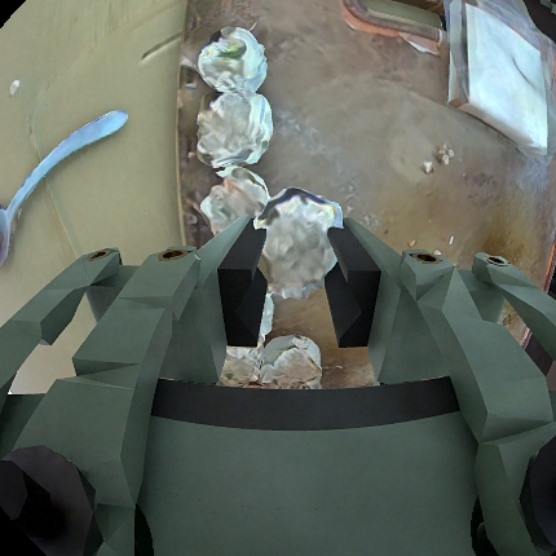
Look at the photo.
Report the depth value at the light blue spoon near (89, 132).
Around 0.124 m

Is it the case that the surface at (367, 139) lies farther from the camera than the dumpling near (304, 216)? Yes or no?
Yes

Find the real distance, not the image one, between the dumpling near (304, 216) and the surface at (493, 254).
Around 0.153 m

